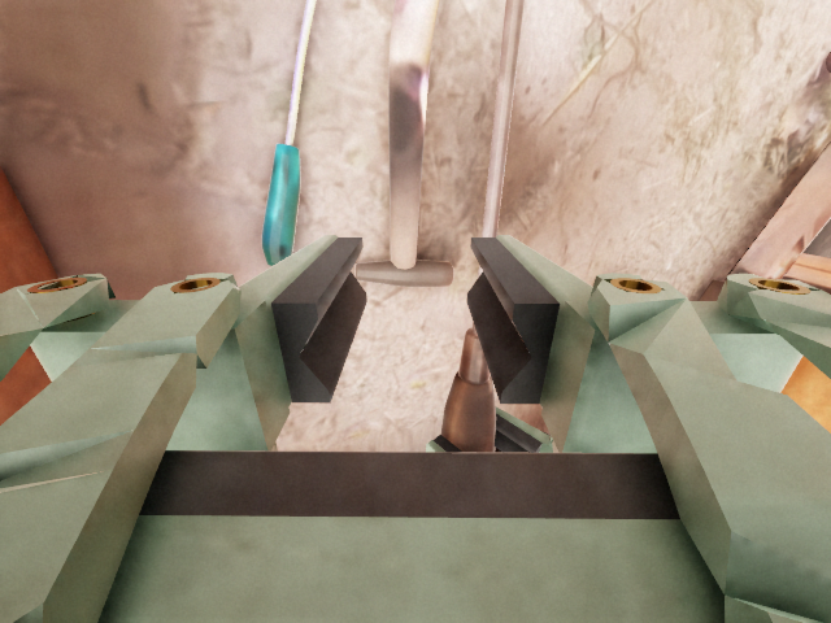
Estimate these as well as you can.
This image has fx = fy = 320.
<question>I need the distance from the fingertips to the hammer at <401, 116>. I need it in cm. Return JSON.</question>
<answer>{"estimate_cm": 18.7}</answer>
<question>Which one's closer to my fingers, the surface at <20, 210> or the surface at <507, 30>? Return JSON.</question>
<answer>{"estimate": "surface at <507, 30>"}</answer>
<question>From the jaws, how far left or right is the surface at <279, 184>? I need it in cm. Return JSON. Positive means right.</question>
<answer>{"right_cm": -10.3}</answer>
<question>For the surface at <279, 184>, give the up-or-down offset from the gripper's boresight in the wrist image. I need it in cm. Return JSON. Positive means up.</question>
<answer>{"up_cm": 1.4}</answer>
